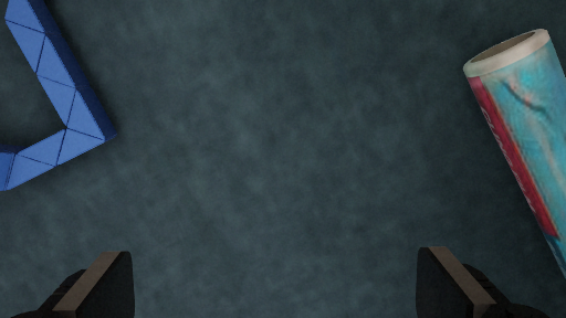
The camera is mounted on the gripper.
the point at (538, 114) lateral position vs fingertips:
right 143 mm
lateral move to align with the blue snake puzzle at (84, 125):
left 109 mm
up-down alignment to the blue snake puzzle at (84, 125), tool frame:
up 23 mm
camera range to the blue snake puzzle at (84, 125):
302 mm
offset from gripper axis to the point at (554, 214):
right 162 mm and down 28 mm
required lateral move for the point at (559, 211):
right
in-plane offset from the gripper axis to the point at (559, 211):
right 164 mm and down 26 mm
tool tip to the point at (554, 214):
219 mm
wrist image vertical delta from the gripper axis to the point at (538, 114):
up 31 mm
